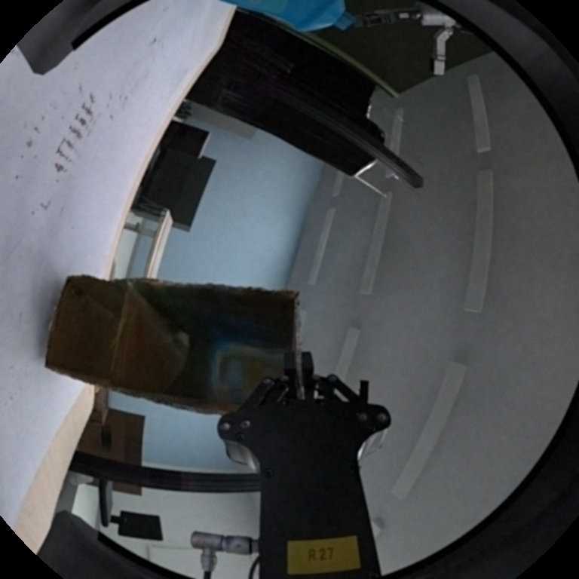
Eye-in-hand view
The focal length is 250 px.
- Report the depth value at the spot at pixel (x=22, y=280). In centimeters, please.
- Roughly 12.1 centimeters.
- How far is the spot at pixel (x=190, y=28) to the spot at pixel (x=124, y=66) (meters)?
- Roughly 0.176 meters.
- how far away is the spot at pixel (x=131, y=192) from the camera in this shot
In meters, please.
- Roughly 0.407 meters.
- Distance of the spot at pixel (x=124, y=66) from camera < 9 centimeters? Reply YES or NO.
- NO.
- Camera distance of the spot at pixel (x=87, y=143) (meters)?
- Roughly 0.157 meters.
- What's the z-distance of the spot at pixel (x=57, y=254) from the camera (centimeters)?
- Roughly 17.6 centimeters.
